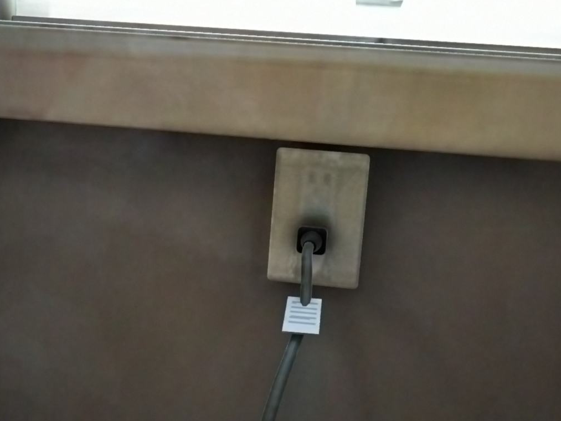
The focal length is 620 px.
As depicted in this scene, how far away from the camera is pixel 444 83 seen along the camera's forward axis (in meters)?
0.494

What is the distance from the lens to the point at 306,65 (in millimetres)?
504

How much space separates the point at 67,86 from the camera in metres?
0.529

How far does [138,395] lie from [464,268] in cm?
31.5

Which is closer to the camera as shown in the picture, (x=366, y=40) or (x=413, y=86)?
(x=413, y=86)

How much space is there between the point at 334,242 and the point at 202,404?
7.64 inches

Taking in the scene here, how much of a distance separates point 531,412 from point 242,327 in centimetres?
26.0

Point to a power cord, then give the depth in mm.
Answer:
[305,319], 416 mm

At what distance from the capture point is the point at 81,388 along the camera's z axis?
578 millimetres

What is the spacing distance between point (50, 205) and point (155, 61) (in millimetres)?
164

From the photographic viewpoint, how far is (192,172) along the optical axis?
1.780 feet

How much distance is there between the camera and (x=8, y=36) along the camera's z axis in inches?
20.87

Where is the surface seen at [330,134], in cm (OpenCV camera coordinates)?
(4.1, -6.2, 50.8)

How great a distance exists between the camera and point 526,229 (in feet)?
1.692

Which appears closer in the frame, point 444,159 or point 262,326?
point 444,159

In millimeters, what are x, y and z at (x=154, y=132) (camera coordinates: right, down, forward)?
(-110, -68, 542)

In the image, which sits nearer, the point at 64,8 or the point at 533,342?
the point at 533,342

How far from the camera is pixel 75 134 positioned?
55.1 centimetres
